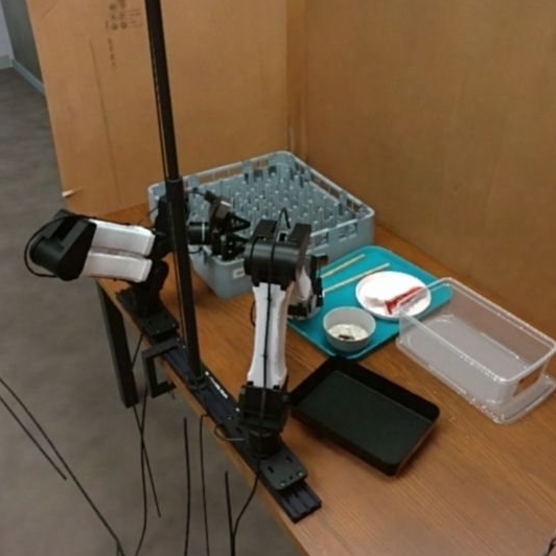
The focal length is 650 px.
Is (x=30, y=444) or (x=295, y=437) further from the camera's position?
(x=30, y=444)

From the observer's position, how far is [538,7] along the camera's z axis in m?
1.285

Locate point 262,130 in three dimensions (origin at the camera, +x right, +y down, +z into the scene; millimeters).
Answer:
(-51, -498, 2187)

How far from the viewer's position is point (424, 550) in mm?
1099

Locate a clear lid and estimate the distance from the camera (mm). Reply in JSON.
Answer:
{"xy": [527, 402], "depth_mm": 1357}

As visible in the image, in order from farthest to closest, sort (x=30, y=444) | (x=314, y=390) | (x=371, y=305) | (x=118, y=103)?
(x=30, y=444) → (x=118, y=103) → (x=371, y=305) → (x=314, y=390)

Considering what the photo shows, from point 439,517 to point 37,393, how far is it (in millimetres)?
1747

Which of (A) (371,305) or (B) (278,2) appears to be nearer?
(A) (371,305)

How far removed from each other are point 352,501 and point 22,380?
1.715 meters

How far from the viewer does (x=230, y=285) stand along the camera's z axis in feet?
5.387

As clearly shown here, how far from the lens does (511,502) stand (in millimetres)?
1171

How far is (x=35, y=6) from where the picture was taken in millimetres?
1618

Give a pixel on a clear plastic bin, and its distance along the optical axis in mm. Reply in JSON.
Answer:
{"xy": [431, 320], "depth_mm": 1571}

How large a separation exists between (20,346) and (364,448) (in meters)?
1.869

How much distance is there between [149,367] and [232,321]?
0.236m

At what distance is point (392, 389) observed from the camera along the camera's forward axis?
1.362 m

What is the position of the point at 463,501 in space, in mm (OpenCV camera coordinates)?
(336, 404, 1175)

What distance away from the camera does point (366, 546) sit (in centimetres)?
110.7

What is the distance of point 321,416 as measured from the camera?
1338mm

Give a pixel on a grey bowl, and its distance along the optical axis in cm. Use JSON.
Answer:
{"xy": [338, 319], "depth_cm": 155.3}

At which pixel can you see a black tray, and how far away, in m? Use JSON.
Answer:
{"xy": [331, 409], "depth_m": 1.354}
